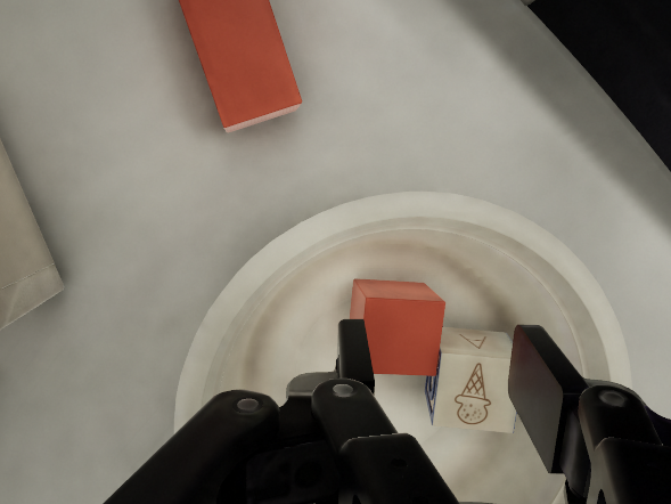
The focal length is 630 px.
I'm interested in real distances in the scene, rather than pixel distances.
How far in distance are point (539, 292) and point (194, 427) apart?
0.156 metres

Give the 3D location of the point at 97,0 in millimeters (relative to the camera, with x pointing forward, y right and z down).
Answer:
(232, -88, -93)

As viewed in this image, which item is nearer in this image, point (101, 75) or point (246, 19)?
point (246, 19)

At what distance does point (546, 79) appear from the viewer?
10.20 inches

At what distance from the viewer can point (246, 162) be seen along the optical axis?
247 mm

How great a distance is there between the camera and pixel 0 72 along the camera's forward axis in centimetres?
23.1

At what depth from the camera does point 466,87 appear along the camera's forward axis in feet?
0.837

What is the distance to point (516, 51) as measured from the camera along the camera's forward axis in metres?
0.256

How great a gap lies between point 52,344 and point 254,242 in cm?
8.8

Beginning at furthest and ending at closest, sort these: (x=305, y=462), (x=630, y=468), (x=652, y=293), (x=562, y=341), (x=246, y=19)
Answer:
(x=652, y=293), (x=562, y=341), (x=246, y=19), (x=305, y=462), (x=630, y=468)

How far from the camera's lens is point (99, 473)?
10.04 inches

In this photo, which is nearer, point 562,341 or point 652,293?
point 562,341

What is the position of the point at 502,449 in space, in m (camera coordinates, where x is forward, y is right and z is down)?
(0.258, 0.069, 0.082)

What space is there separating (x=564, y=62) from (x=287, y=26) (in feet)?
0.377

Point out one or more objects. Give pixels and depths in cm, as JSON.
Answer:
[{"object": "red block", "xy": [394, 347], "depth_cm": 22.8}]

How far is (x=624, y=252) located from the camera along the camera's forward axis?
27.4cm

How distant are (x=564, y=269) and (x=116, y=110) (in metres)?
0.172

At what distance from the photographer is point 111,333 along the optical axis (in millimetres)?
249
